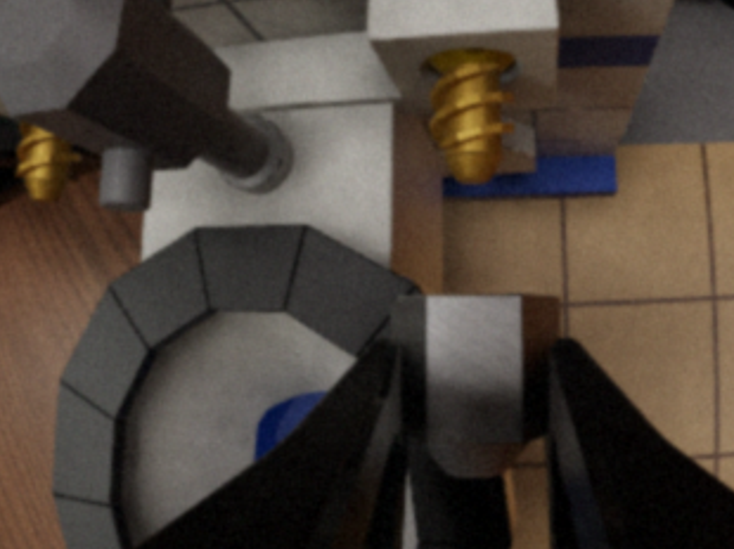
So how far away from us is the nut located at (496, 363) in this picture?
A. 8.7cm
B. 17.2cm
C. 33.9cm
A

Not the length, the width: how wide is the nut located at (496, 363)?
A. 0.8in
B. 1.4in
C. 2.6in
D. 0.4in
A

